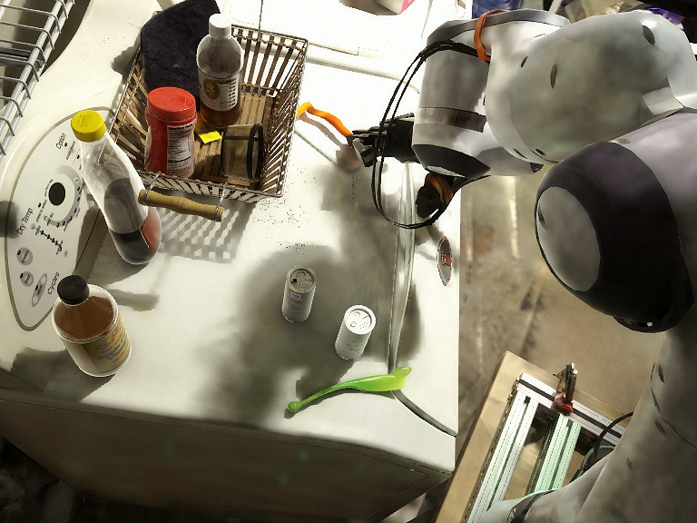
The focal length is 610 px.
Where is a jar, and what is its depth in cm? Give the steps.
Position in the image: (179, 155)
Endpoints: (146, 141), (195, 143)
Apparent size = √((195 - 146)² + (143 - 141)²) = 49 px
Real size ≈ 6.9 cm
Depth = focal length · real size / apparent size = 610 · 6.9 / 49 = 85.9 cm
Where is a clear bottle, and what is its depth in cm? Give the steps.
Position in the image: (122, 211)
Endpoints: (99, 207), (143, 186)
Apparent size = √((143 - 99)² + (207 - 186)²) = 49 px
Real size ≈ 6.4 cm
Depth = focal length · real size / apparent size = 610 · 6.4 / 49 = 79.7 cm
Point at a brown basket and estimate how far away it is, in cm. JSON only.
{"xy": [257, 107], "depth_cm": 104.7}
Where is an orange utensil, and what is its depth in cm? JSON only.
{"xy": [337, 126], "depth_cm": 102.4}
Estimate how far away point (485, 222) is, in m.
2.165
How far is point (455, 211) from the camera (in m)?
1.095
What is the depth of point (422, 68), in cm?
118.5
